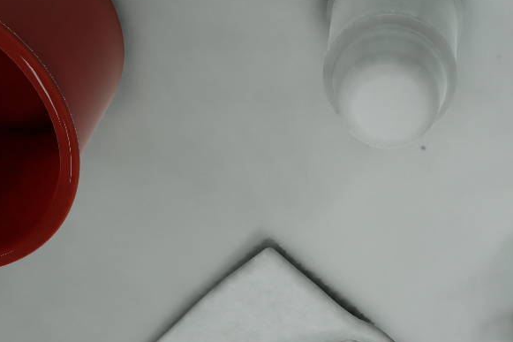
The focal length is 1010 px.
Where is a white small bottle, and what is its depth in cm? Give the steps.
Location: (398, 101)
Edges: (327, 45), (456, 52)
Span in pixels = √((456 − 327)² + (52 − 45)²) = 129 px
True span ≈ 3.7 cm
Depth = focal length × true span ÷ span in pixels = 1010 × 3.7 ÷ 129 = 29.0 cm
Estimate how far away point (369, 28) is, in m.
0.287
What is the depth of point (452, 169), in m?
0.370
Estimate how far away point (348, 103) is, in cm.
28.1
